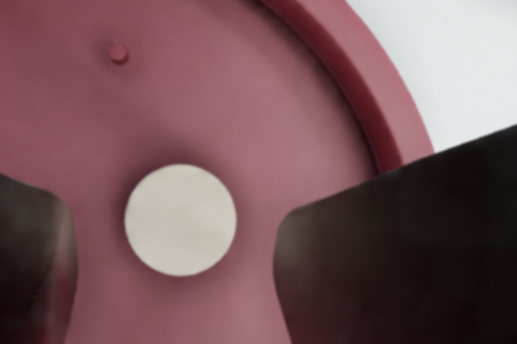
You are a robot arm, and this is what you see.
Prompt: What two moves in the plane at right angles to the fingers would put the TCP in line with pixel (x=494, y=47) (inches)? Leave out the unit. Positive means right and up.
Response: [+2.5, +0.4]

Prompt: What two moves in the plane at right angles to the fingers would put the TCP in line with pixel (x=314, y=17) (inches)? Leave out the unit. Positive means right and up.
Response: [+0.9, +0.8]

Prompt: What's the z-distance of pixel (x=314, y=17) from the camera (inches)? Leave out the unit.
Response: 3.5

Prompt: What's the remaining forward stroke to pixel (x=494, y=47) (inches)? Leave out the unit.
Response: 1.5

